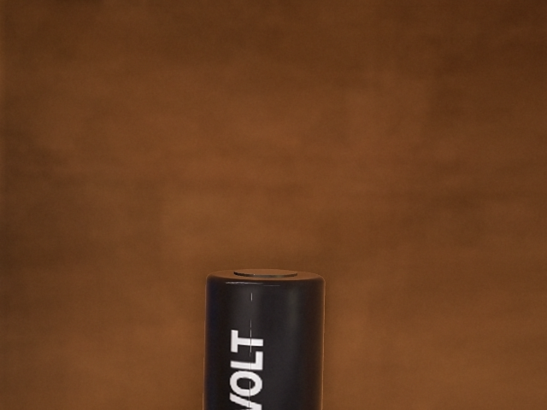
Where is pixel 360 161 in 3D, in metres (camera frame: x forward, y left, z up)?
(0.127, -0.017, 0.008)

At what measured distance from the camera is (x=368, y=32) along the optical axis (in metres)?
0.127

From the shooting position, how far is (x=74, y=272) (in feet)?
0.419

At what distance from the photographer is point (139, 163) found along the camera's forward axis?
12.7 cm

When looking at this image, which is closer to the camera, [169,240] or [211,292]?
[211,292]

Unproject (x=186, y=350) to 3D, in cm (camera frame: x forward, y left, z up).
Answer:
(12.8, 1.7, -2.8)

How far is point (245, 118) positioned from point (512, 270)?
0.195ft

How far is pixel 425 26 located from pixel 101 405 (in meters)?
0.097

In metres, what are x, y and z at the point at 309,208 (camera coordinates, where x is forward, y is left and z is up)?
(0.127, -0.007, -0.001)

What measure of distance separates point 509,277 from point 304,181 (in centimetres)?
4.4

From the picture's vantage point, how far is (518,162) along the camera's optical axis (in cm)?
12.7

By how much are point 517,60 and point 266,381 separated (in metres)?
0.087

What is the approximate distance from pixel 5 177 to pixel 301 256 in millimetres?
59

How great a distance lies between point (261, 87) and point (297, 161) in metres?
0.016

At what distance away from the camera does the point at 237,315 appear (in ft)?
0.236

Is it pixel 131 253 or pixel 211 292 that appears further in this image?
pixel 131 253

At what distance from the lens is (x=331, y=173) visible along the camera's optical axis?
12.7 centimetres

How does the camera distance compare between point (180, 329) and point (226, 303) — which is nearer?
point (226, 303)

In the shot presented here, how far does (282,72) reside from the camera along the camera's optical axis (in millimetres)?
127

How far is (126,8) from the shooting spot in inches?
5.01

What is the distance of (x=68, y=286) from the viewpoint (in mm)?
128
